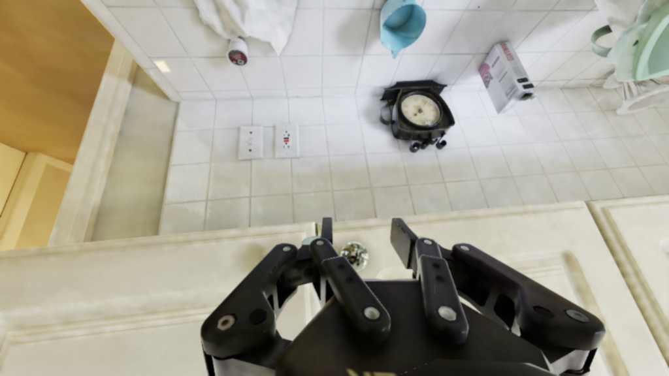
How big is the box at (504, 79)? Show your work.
True span ≈ 17.6 cm
Edges: (490, 51), (518, 105)
Span in pixels = √((518 − 490)² + (105 − 51)²) = 61 px
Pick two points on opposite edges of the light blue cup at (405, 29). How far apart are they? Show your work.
True span ≈ 9.6 cm
Edges: (380, 29), (424, 29)
Span in pixels = 424 − 380 = 44 px
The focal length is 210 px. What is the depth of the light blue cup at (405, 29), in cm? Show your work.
Depth = focal length × true span ÷ span in pixels = 210 × 9.6 ÷ 44 = 45.8 cm
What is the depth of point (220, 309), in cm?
7.5
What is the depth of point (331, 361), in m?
0.061
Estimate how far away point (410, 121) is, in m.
0.635
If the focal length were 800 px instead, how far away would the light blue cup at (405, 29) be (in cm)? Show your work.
Depth = focal length × true span ÷ span in pixels = 800 × 9.6 ÷ 44 = 174.5 cm
